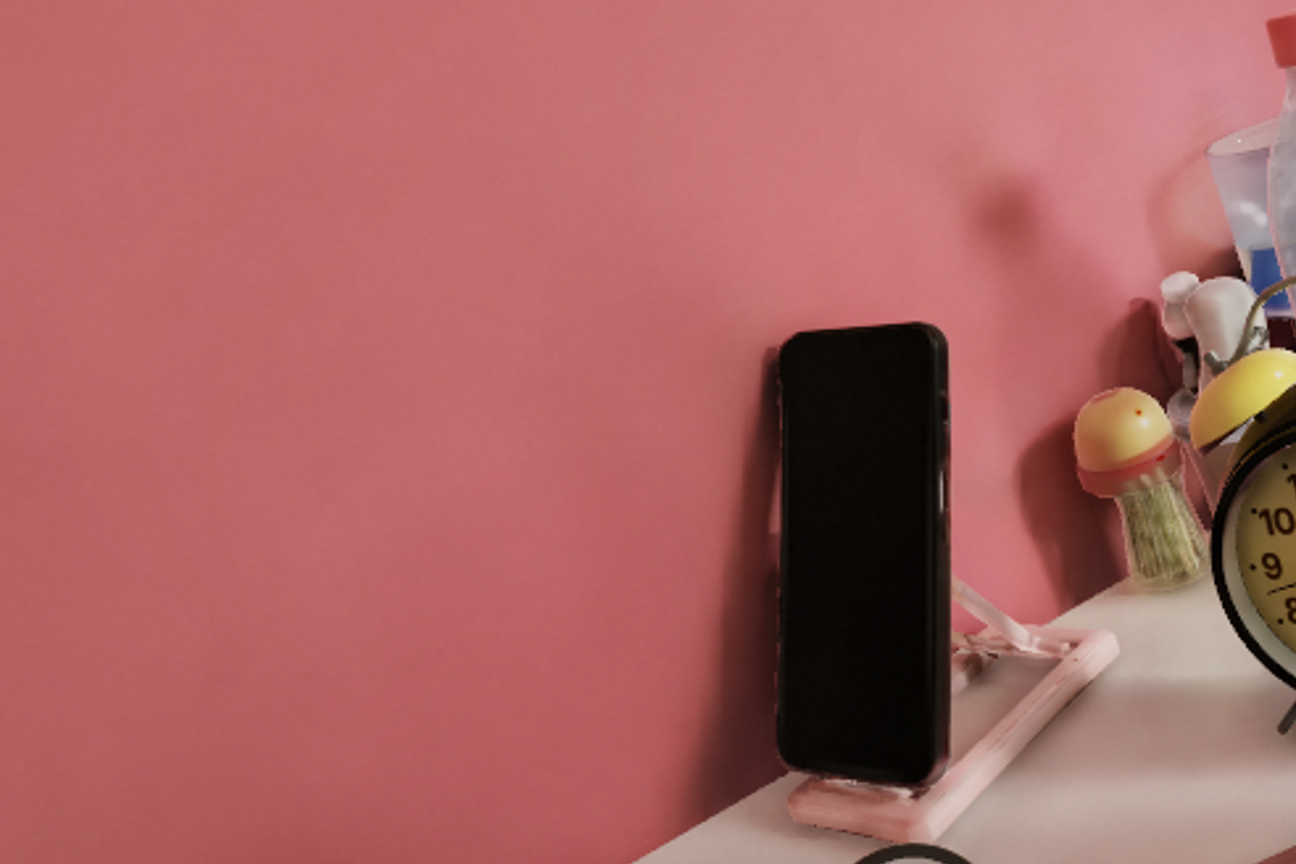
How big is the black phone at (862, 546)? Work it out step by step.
Real size ≈ 17.7 cm
Endpoints: (862, 327), (862, 781)
Apparent size = 781 - 327 = 454 px
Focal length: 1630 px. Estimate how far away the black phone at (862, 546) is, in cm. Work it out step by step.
Depth = focal length · real size / apparent size = 1630 · 17.7 / 454 = 63.5 cm
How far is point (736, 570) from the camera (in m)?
0.690
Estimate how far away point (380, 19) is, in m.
0.623
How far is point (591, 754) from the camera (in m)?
0.660
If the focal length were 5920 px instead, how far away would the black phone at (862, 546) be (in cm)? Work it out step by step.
Depth = focal length · real size / apparent size = 5920 · 17.7 / 454 = 230.8 cm
